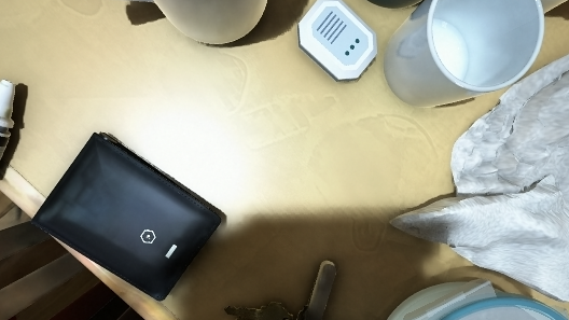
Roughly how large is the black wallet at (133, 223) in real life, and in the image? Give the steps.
Actual size ≈ 11.4 cm
Edge pixels: (63, 174), (189, 263)
Apparent size = √((189 - 63)² + (263 - 174)²) = 154 px
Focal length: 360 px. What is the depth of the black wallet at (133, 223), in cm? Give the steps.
Distance = focal length · actual size / apparent size = 360 · 11.4 / 154 = 26.6 cm
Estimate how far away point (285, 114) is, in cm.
29.4
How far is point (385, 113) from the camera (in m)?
0.30
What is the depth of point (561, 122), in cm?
27.0
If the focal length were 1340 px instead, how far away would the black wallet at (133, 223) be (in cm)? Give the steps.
Distance = focal length · actual size / apparent size = 1340 · 11.4 / 154 = 99.2 cm
